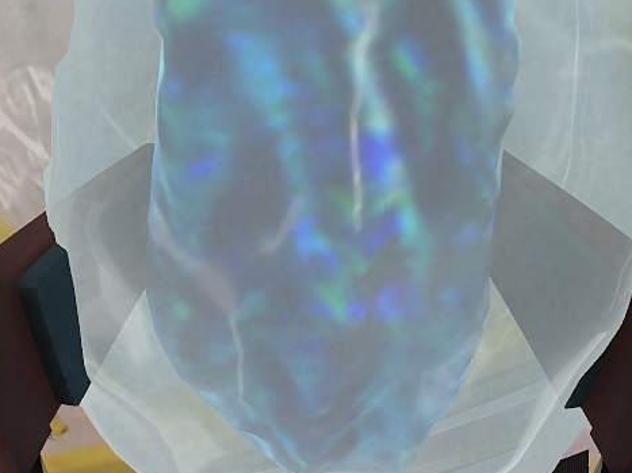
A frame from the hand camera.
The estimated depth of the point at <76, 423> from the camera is 7.2 in.
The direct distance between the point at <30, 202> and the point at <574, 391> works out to 6.1 in.
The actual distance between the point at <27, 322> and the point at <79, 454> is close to 7.3 in.
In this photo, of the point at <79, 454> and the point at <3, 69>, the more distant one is the point at <79, 454>.
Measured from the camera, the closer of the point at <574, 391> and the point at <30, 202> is the point at <574, 391>.
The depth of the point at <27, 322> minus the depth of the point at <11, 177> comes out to -3.4 in.
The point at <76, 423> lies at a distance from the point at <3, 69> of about 5.8 in.
